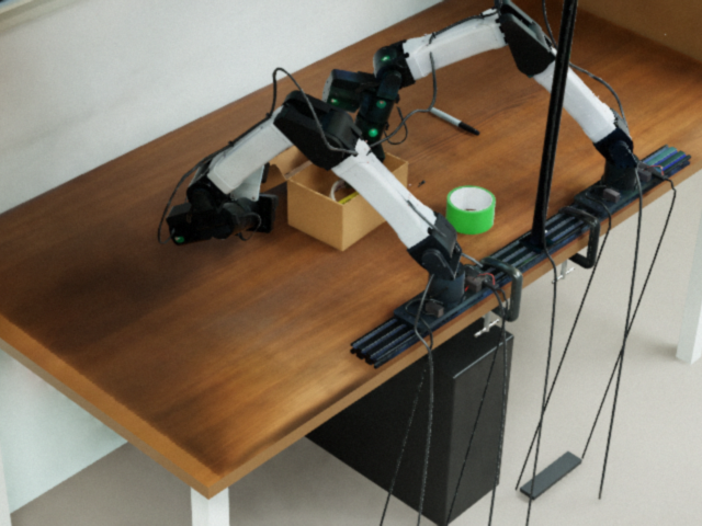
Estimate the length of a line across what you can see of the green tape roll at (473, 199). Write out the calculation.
True size: about 8.9 cm
Edges: (446, 207), (494, 212)
Size in pixels = sqrt((494 - 446)^2 + (212 - 207)^2) = 48 px
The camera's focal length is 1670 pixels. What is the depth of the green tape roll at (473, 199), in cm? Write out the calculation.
Distance from the camera = focal length * true size / size in pixels = 1670 * 8.9 / 48 = 309.6 cm
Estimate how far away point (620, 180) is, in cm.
315.3
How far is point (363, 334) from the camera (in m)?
2.860
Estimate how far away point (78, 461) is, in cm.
361.2
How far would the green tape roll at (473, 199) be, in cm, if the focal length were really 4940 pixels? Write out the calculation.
Distance from the camera = focal length * true size / size in pixels = 4940 * 8.9 / 48 = 916.0 cm
